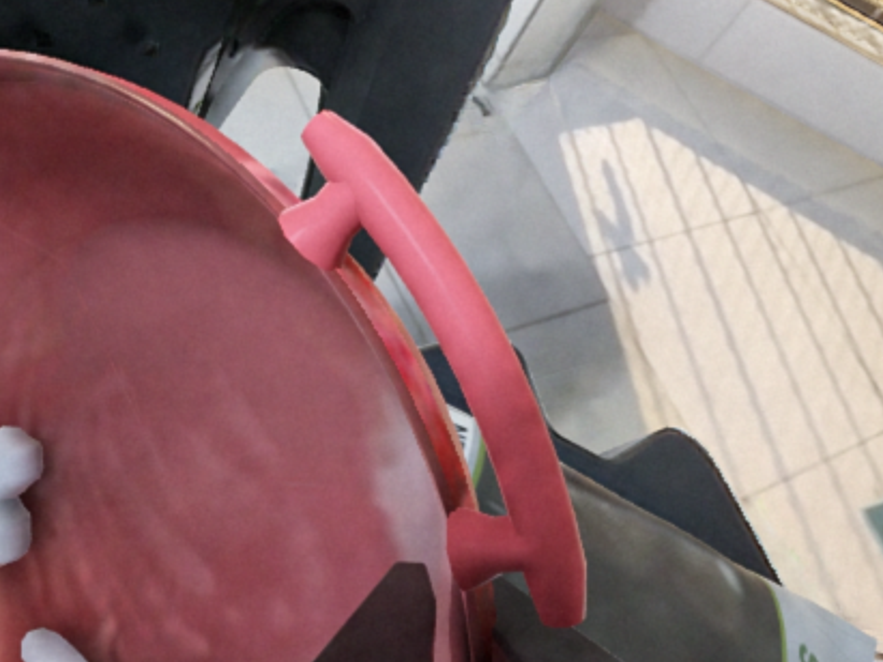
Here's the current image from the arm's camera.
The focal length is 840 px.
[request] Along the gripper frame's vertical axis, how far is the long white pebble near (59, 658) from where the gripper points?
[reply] down 37 mm
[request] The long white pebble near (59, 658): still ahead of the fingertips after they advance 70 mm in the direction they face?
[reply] nope
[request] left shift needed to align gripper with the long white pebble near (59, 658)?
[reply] yep
